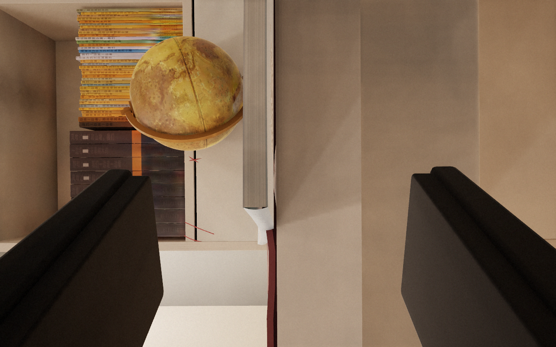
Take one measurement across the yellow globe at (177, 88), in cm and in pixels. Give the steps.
True size ~ 19.9 cm
Edges: (135, 67), (240, 120)
Size in the image = sqrt((240 - 135)**2 + (120 - 67)**2) = 118 px
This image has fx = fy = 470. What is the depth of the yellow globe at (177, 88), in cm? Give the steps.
Depth = focal length * true size / size in the image = 470 * 19.9 / 118 = 79.3 cm
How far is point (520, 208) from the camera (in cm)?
96.9
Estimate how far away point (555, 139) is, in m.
0.967
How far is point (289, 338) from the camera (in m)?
0.155
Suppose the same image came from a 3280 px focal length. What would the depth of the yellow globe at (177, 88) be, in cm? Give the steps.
Depth = focal length * true size / size in the image = 3280 * 19.9 / 118 = 553.2 cm
